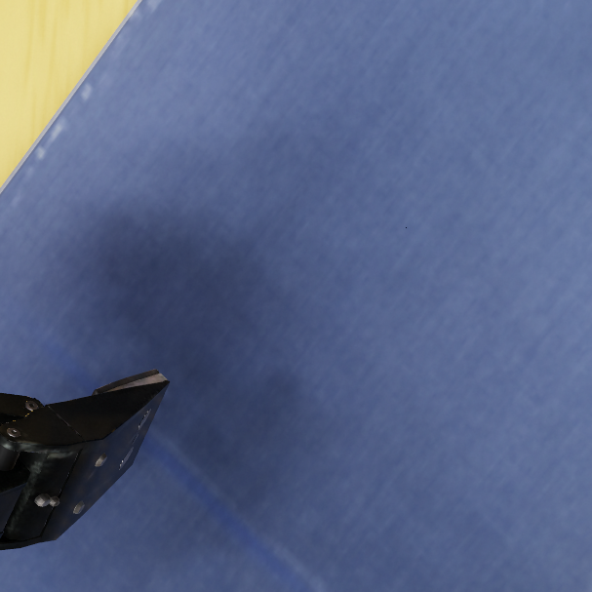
Pixel (454, 184) is how far from pixel (273, 242)? Give it in centimeters.
5.2
Could you estimate how far pixel (454, 184) is from the camera? Give it in centimeters.
73.2
Work out how far pixel (54, 307) is from the camera's viewpoint. Give it in centimeters.
78.1
At what distance from the camera does pixel (251, 247) appear? Give it in centimeters.
75.7
Can you tell how far pixel (485, 502) is from the camera? Give it in centimeters.
71.2
How far is pixel (273, 242) from where the picture was taken? Give it in centimeters.
75.4
What's the 3D distance pixel (54, 307) to pixel (143, 83)? Give it in centimeters.
6.4
